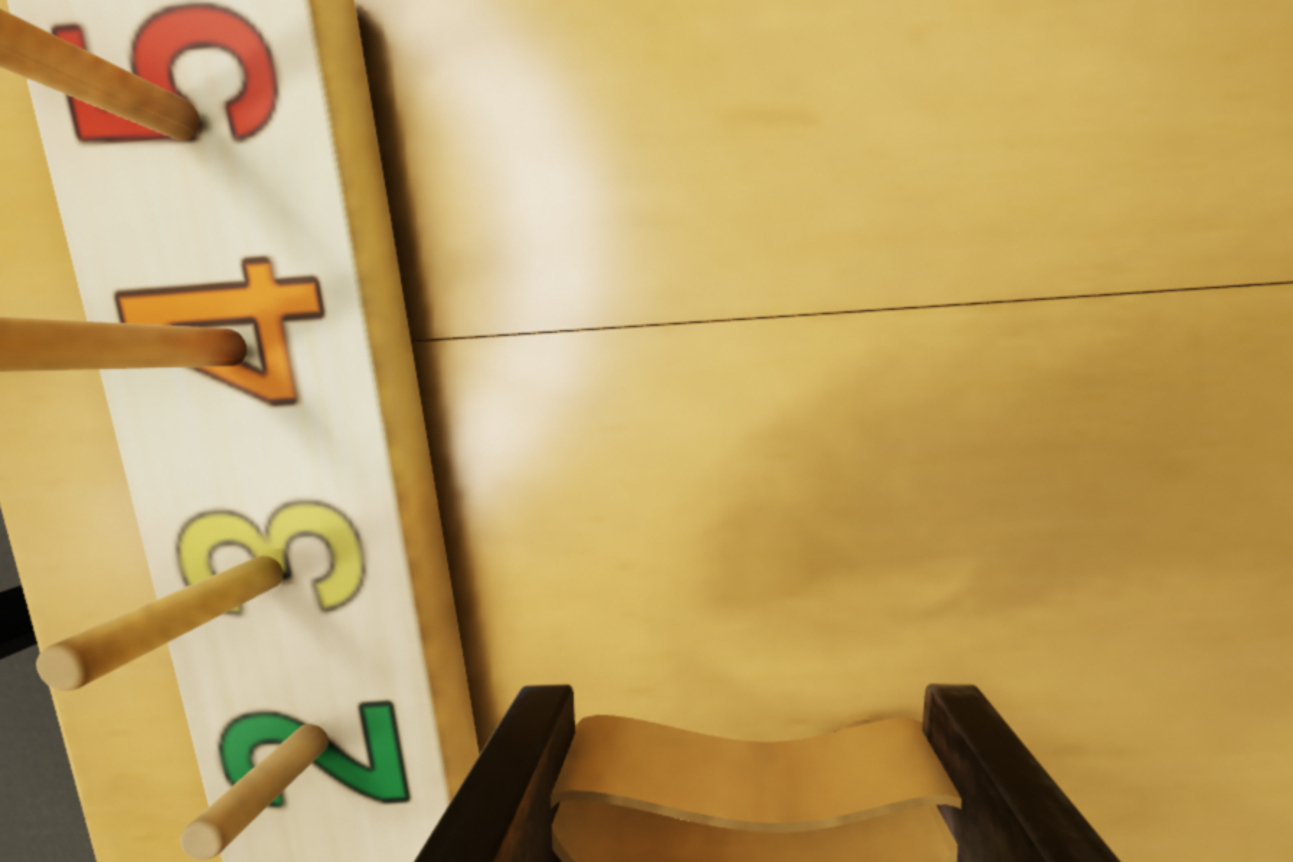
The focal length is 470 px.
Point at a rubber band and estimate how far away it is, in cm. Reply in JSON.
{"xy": [858, 852], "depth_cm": 6.5}
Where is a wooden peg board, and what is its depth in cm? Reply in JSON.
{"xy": [322, 727], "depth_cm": 9.8}
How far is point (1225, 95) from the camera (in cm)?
9.3
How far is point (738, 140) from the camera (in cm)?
9.5
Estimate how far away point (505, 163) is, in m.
0.096
